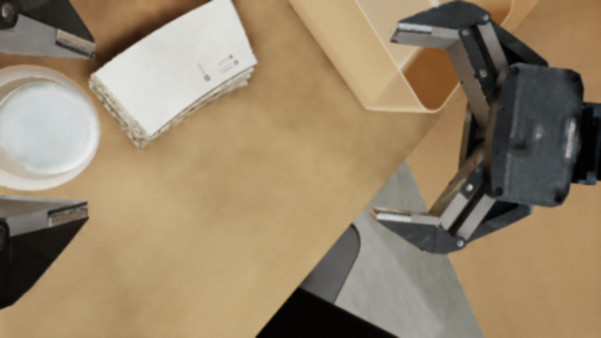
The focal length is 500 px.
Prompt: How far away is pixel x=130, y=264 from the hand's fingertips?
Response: around 253 millimeters

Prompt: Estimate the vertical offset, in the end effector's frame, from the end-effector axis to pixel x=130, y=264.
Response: 97 millimeters down

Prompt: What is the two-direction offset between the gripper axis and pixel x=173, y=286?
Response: 48 millimeters left; 120 millimeters down

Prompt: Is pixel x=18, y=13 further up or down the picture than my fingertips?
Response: up

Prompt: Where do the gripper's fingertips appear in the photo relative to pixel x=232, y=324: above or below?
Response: above

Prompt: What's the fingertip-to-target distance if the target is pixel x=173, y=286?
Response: around 275 millimeters

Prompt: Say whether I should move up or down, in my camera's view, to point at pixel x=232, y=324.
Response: down

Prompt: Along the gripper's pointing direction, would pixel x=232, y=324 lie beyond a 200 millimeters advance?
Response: yep

